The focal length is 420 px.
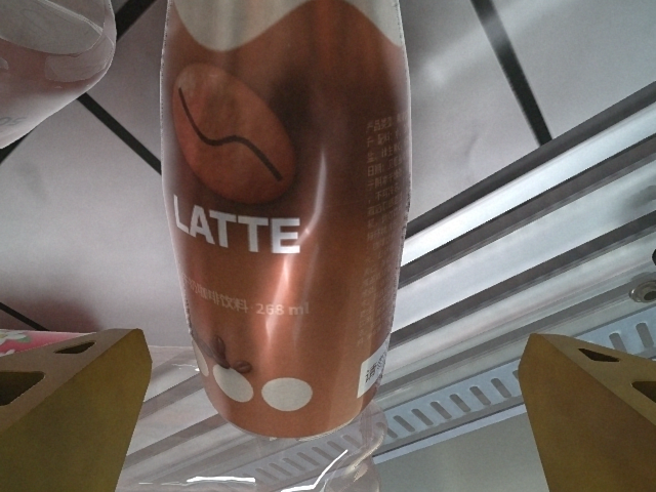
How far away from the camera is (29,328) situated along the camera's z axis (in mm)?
176

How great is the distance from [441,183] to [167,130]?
87 millimetres

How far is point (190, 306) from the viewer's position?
98 millimetres

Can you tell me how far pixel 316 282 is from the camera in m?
0.082

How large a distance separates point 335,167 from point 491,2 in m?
0.069

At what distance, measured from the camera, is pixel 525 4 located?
0.104 meters

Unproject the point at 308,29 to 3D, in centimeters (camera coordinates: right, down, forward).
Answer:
(-0.3, -3.3, 6.4)

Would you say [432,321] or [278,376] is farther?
[432,321]

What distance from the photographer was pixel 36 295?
0.165 m

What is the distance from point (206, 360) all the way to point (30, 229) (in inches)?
3.59

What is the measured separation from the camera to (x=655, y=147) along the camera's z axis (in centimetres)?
13.5

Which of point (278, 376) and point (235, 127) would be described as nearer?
point (235, 127)

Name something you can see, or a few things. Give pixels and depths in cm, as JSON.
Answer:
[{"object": "brown plastic bottle", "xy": [273, 215], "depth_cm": 7.5}]

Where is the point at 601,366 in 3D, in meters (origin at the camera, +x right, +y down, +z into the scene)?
(0.048, 0.021, 0.073)

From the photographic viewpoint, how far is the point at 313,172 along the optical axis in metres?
0.072

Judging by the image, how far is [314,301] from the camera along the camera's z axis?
8.5cm

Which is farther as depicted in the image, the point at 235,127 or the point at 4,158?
the point at 4,158
